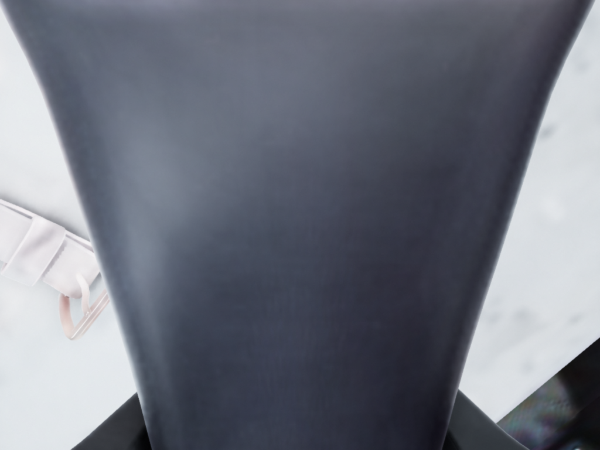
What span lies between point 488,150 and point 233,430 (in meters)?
0.039

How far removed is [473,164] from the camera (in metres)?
0.059

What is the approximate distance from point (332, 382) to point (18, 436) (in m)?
0.230

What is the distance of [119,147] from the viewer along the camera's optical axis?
2.28 inches

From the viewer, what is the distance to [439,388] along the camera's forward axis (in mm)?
68

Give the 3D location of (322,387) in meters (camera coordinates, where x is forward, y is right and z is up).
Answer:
(0.066, 0.002, -0.017)

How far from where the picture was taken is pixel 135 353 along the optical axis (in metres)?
0.067

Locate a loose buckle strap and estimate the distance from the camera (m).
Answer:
(34, 241), 0.195 m

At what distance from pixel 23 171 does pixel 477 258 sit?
17.3 cm

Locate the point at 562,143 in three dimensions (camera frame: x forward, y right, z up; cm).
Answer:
(19.4, 8.0, 2.5)

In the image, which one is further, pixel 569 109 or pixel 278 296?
pixel 569 109

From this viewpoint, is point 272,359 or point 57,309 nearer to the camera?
point 272,359

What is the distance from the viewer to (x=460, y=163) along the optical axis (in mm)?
59

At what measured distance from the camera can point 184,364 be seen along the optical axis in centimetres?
6.5

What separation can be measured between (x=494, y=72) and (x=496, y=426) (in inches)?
1.81

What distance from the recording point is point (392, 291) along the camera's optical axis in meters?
0.061

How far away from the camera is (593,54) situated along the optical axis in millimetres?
181

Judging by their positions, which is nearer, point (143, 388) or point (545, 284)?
point (143, 388)
